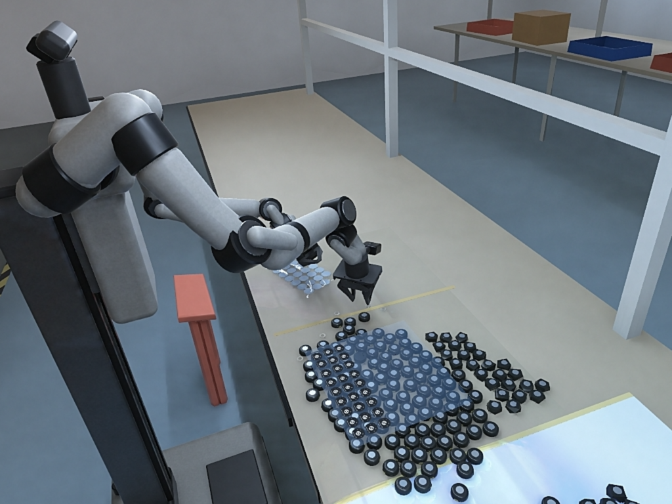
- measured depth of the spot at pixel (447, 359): 3.6 feet
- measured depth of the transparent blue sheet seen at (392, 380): 3.5 feet
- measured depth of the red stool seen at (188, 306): 6.0 feet
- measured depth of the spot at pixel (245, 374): 7.1 feet
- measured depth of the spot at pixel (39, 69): 2.7 feet
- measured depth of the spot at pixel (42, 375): 7.4 feet
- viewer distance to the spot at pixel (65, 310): 3.3 feet
